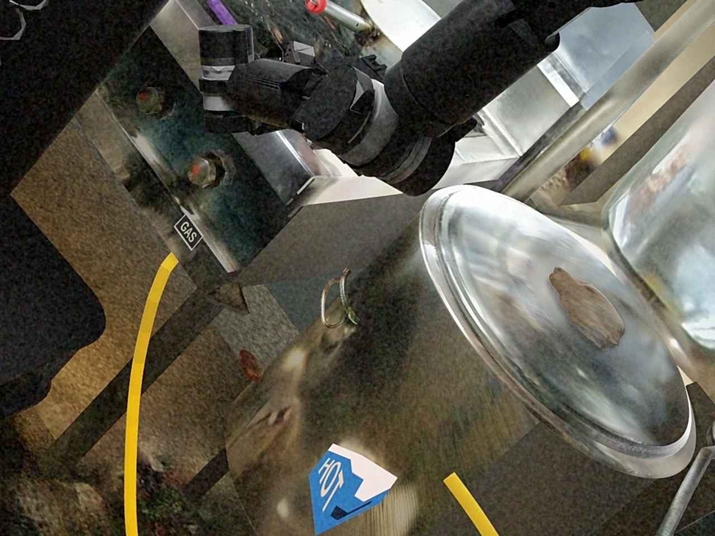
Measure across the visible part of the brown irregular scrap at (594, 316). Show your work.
Actual size ≈ 14.5 cm
Edge pixels: (551, 273), (619, 340)
Size in pixels = √((619 - 551)² + (340 - 273)²) = 95 px
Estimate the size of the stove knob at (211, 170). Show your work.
Actual size ≈ 7.3 cm
Edge pixels: (188, 177), (233, 164)
Size in pixels = √((233 - 188)² + (177 - 164)²) = 47 px
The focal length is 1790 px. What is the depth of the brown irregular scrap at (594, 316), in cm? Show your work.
Distance = focal length × actual size / size in pixels = 1790 × 14.5 / 95 = 273.2 cm
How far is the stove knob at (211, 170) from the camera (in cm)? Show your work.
Distance = focal length × actual size / size in pixels = 1790 × 7.3 / 47 = 278.0 cm
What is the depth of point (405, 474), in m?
2.620
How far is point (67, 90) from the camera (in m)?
2.251
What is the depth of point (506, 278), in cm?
265.5
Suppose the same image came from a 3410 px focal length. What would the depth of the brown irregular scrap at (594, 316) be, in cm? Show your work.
Distance = focal length × actual size / size in pixels = 3410 × 14.5 / 95 = 520.5 cm
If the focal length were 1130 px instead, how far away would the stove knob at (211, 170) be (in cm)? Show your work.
Distance = focal length × actual size / size in pixels = 1130 × 7.3 / 47 = 175.5 cm
